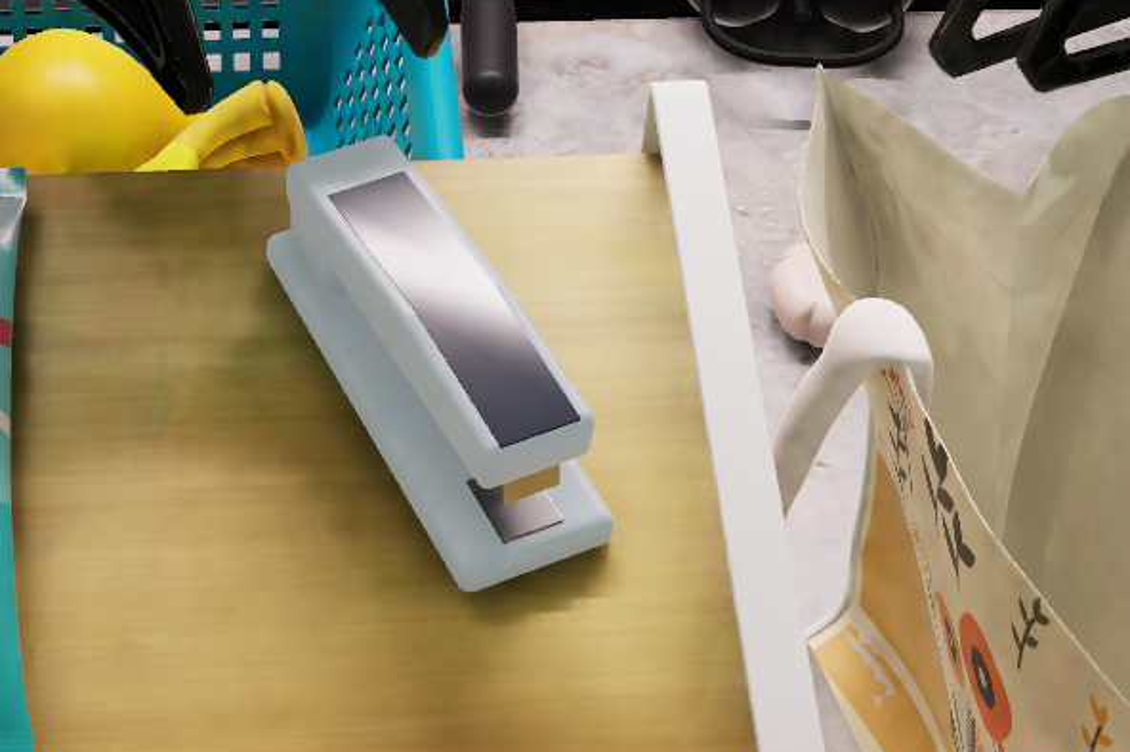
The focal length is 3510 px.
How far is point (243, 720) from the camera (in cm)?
70.9
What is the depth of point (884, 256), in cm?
97.2
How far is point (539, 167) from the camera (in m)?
0.815
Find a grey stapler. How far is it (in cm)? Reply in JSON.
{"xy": [489, 415], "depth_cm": 71.0}
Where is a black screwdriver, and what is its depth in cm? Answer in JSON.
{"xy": [495, 71], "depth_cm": 126.8}
